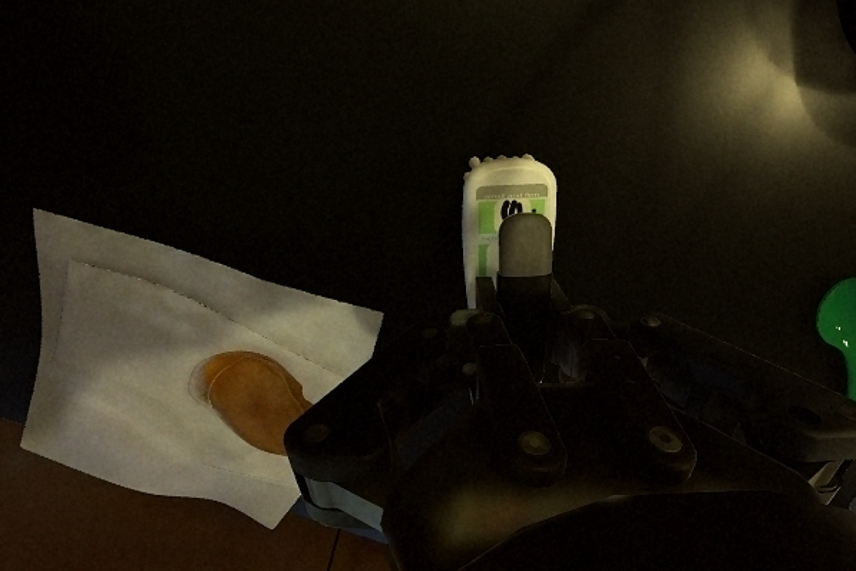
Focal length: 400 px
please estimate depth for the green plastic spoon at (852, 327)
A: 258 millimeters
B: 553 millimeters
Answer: A
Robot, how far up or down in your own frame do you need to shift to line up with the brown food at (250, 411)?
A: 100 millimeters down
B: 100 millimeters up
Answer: A
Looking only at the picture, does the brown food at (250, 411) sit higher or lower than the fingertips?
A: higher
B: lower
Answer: B
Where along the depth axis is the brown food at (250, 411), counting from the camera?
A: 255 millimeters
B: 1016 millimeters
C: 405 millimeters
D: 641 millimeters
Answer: A
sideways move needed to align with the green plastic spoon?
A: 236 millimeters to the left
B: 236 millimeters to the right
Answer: B
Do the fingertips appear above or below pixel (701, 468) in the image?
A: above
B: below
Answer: A
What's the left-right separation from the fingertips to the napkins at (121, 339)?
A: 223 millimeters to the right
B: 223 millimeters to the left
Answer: B
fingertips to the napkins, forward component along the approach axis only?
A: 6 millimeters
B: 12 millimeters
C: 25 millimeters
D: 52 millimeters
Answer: D
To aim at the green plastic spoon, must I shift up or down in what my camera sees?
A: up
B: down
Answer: B
